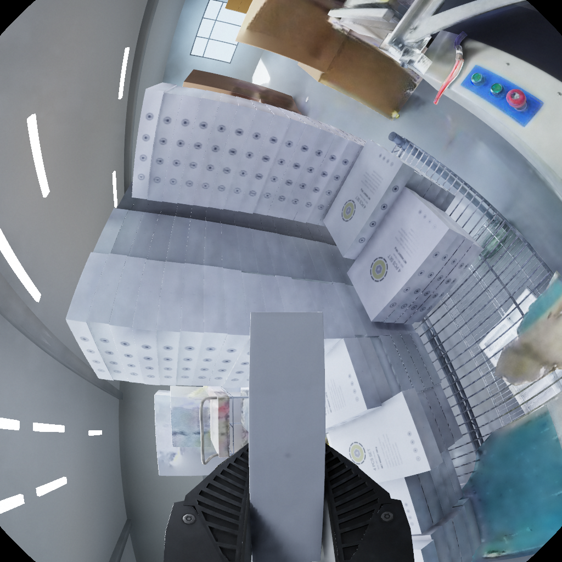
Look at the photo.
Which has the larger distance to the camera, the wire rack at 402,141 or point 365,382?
The wire rack at 402,141.

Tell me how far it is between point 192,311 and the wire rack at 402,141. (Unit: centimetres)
59 cm.

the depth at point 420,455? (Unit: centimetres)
23 cm.

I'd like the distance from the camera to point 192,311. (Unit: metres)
0.30 m.

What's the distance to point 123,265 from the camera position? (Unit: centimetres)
30 cm.

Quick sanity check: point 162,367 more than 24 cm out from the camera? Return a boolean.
True

